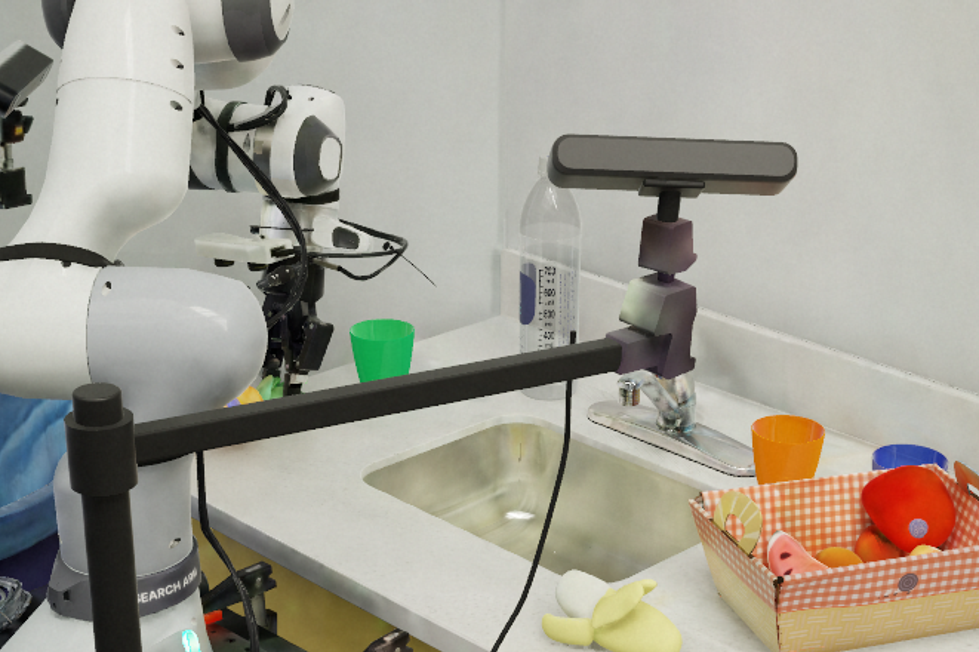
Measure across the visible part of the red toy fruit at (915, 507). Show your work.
True span ≈ 7.4 cm
Opposite edges: (877, 527), (947, 492)
Apparent span = √((947 − 877)² + (527 − 492)²) = 78 px
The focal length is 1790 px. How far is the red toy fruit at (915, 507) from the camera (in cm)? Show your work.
Depth = focal length × true span ÷ apparent span = 1790 × 7.4 ÷ 78 = 169.8 cm
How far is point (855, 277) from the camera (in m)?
2.005
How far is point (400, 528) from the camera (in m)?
1.836
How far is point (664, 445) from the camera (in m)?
2.017
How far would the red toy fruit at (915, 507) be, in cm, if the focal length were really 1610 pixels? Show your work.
Depth = focal length × true span ÷ apparent span = 1610 × 7.4 ÷ 78 = 152.7 cm
